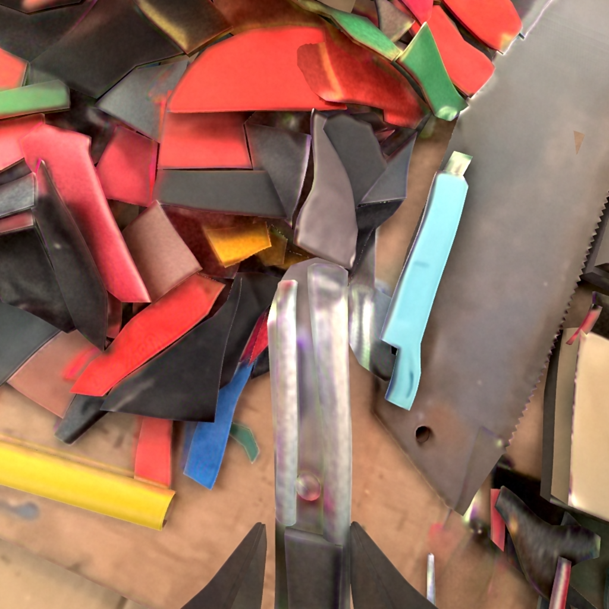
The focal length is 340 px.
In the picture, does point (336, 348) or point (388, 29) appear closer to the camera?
point (336, 348)

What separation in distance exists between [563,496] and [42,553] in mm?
256

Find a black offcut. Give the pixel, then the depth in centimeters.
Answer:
[167,382], 16.3 centimeters

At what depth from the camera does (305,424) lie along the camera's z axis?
10.4 centimetres

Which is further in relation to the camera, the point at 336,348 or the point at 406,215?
the point at 406,215

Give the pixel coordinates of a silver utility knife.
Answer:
(314, 354)

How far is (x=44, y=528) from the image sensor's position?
0.171 meters

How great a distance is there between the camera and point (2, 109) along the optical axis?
16.7 cm

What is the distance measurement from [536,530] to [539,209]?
0.556ft

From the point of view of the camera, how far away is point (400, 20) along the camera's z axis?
17.0 cm

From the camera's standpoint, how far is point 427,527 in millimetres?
178

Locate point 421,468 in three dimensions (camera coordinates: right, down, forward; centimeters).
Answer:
(6.3, 8.7, 17.8)

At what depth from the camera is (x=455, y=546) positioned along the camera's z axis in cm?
17.7

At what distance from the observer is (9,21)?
7.71 inches

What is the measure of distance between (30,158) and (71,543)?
0.191 m

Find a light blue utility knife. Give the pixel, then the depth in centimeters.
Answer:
(449, 204), 17.6 centimeters

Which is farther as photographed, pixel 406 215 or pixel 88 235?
pixel 406 215

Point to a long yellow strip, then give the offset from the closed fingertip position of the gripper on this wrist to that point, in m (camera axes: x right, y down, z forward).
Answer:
[33,477], offset (-0.131, 0.014, 0.060)

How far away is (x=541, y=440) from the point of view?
186 mm

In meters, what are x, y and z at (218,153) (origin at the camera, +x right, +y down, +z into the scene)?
(-0.040, -0.071, 0.157)

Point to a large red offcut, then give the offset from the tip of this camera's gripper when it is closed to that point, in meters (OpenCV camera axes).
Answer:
[250,71], offset (-0.024, -0.175, 0.048)

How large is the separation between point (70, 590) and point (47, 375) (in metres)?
0.115
